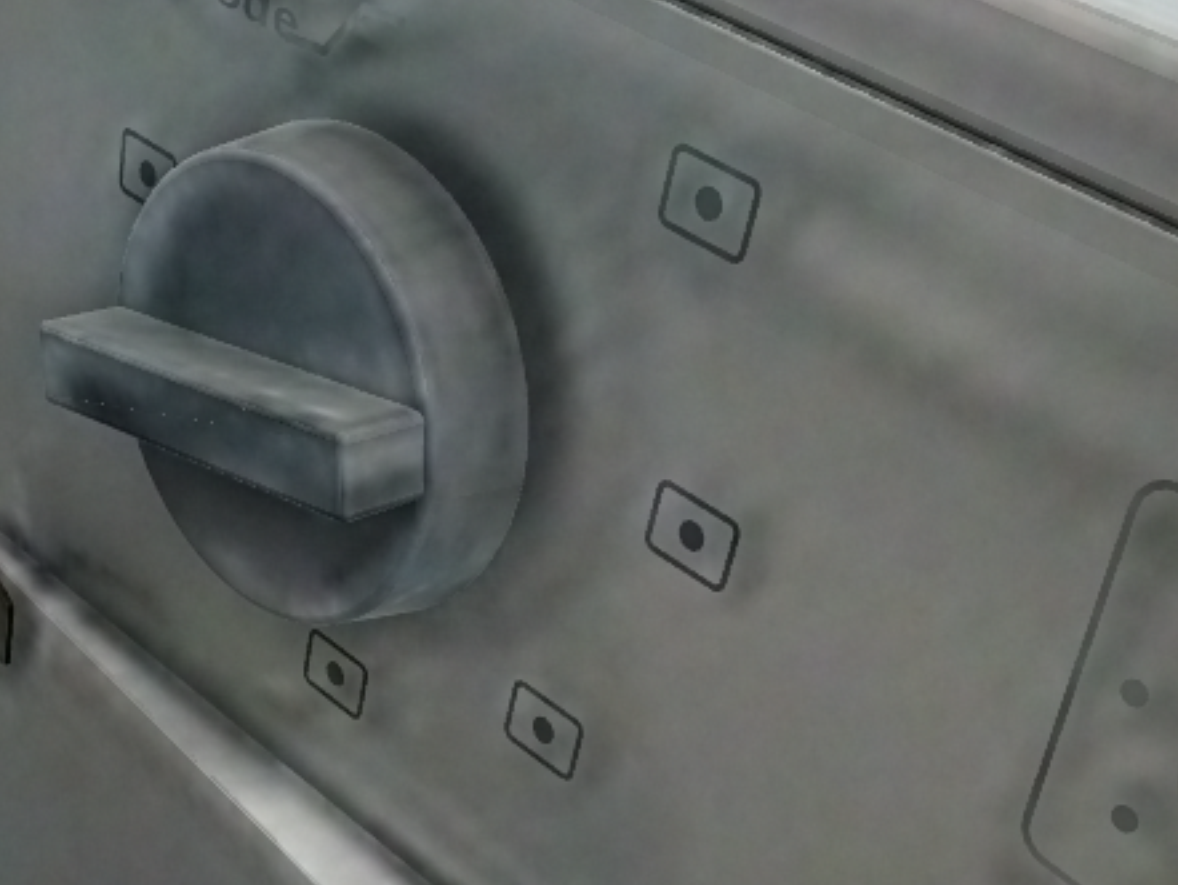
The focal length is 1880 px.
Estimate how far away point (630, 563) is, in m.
0.153
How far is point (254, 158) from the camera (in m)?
0.153
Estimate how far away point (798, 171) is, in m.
0.132
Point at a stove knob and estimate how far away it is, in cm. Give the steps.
Pixel: (254, 326)
Edge pixels: (150, 194), (495, 552)
Span in pixels = √((495 − 150)² + (552 − 194)²) = 497 px
Actual span ≈ 4.3 cm
Depth = focal length × actual span / span in pixels = 1880 × 4.3 / 497 = 16.3 cm
